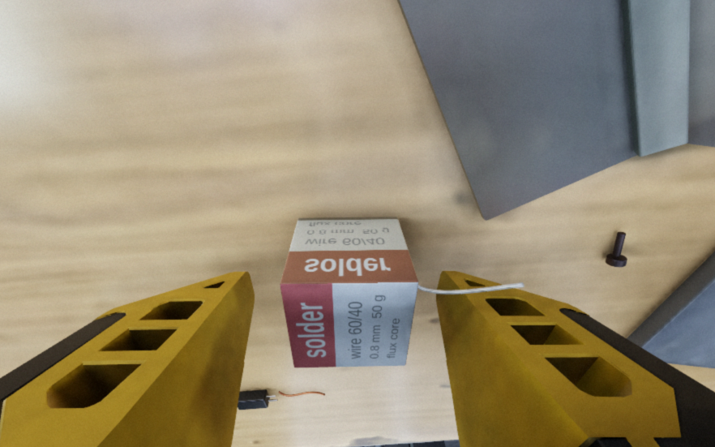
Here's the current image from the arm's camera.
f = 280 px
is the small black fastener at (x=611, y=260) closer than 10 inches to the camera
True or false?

true

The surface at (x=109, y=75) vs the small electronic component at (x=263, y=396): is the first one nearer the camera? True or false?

true

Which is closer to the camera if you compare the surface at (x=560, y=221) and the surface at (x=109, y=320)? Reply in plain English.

The surface at (x=109, y=320), by the look of it.

